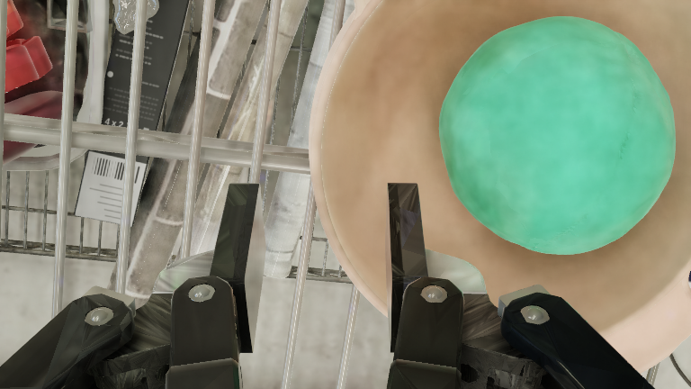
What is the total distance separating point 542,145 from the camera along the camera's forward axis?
18.4 cm

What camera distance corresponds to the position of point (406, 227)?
6.50 inches

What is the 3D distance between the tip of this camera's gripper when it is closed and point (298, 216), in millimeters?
630

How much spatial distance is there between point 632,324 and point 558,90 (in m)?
0.08

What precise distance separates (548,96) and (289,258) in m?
0.66

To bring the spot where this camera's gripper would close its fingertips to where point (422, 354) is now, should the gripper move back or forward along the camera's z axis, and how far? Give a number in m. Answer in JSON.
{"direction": "back", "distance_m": 0.058}

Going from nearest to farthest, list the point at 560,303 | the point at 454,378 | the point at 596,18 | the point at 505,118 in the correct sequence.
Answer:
the point at 454,378, the point at 560,303, the point at 505,118, the point at 596,18

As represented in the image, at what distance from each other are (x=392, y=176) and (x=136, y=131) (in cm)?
8.4

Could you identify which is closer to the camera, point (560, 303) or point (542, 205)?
point (560, 303)

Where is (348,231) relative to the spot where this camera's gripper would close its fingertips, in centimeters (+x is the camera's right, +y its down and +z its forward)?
(0.6, 0.6, 3.2)

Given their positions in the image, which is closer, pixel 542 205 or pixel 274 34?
pixel 542 205

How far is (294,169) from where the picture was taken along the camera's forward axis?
0.810 feet

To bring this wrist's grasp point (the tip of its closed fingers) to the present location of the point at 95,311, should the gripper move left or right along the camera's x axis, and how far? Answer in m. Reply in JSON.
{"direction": "left", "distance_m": 0.041}

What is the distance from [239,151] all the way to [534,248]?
10.0 centimetres

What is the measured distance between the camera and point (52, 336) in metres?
0.13

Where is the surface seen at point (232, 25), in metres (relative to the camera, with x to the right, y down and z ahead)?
(-0.113, -0.169, 0.742)

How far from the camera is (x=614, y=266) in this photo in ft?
0.76

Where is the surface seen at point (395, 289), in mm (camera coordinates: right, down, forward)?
(10, 20, 152)

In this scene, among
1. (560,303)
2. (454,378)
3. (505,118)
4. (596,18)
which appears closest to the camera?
(454,378)

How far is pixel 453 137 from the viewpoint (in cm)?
20.1

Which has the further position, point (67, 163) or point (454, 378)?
point (67, 163)

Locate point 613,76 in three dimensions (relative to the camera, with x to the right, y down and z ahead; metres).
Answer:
(0.067, -0.029, 0.185)

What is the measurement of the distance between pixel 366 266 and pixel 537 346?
8.9 centimetres

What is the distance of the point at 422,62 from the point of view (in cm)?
23.8

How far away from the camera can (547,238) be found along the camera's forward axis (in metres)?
0.20

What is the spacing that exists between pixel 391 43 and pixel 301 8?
1.817 ft

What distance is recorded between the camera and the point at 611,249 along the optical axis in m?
0.24
